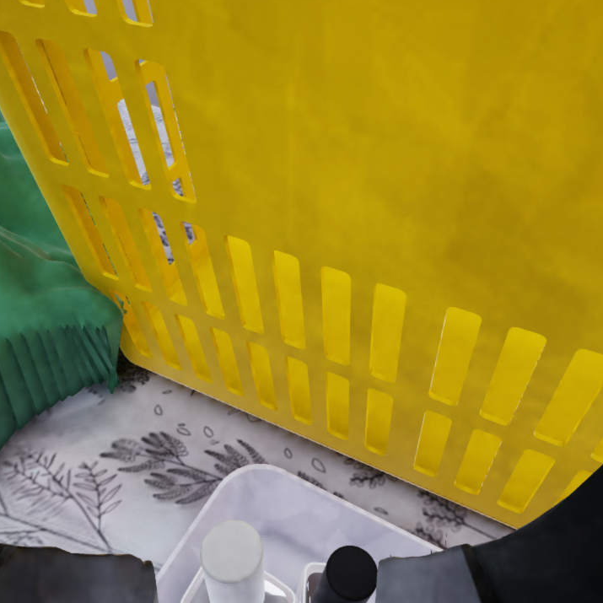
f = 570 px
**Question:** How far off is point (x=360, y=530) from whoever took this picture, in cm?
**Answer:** I'd estimate 17.7 centimeters.

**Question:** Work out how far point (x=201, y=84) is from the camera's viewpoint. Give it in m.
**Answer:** Close to 0.128 meters.

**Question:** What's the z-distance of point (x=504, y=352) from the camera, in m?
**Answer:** The depth is 0.258 meters.

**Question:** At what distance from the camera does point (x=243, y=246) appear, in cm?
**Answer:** 31.1 centimeters or so.

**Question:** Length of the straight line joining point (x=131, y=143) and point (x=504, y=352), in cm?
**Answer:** I'd say 29.4 centimeters.

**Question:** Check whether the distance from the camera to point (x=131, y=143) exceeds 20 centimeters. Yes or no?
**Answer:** Yes

